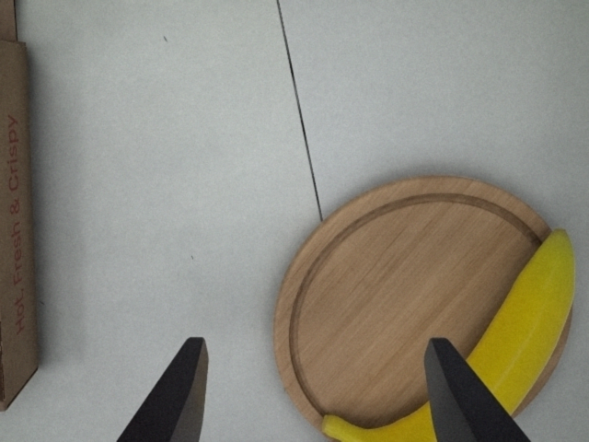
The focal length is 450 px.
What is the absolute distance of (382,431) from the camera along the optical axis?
274 mm

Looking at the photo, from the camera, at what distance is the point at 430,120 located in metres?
0.257

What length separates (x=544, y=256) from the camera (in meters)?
0.253

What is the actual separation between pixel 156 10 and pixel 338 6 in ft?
0.303

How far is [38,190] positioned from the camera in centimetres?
24.4

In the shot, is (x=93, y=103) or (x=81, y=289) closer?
(x=93, y=103)

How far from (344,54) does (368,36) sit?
1.6 centimetres

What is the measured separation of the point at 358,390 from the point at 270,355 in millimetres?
59

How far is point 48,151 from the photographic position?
239mm

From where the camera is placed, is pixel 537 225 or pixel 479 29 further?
pixel 537 225

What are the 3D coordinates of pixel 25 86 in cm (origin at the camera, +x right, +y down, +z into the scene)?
(-13.4, -6.7, 22.6)

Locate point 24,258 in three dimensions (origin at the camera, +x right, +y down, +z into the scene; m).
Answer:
(-0.142, 0.020, 0.239)

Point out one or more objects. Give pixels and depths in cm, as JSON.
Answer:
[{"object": "yellow banana", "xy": [521, 362], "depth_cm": 24.9}]

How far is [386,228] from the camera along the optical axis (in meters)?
0.259

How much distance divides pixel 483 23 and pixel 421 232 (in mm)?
118

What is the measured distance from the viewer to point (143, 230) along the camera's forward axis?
255 millimetres

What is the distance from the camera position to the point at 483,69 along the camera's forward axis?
0.253 meters
